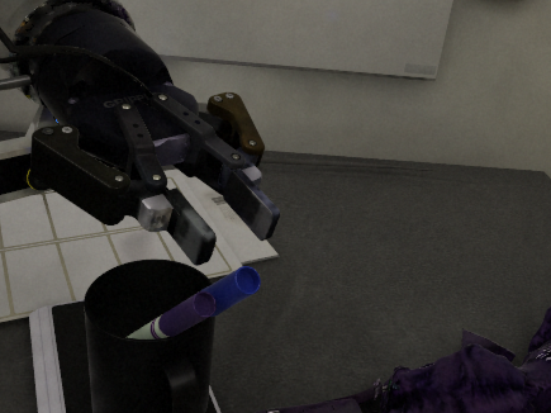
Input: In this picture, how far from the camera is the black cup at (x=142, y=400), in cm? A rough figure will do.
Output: 38
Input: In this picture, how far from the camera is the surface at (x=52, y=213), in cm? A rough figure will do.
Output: 68
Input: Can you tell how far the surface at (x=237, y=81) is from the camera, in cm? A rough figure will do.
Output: 84
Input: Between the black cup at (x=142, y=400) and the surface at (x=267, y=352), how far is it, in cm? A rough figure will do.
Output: 17
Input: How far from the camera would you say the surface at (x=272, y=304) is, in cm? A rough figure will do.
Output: 59
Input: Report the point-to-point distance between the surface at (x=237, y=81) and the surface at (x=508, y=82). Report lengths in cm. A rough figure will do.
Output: 38
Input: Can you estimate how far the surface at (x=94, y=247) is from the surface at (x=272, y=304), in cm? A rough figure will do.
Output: 19
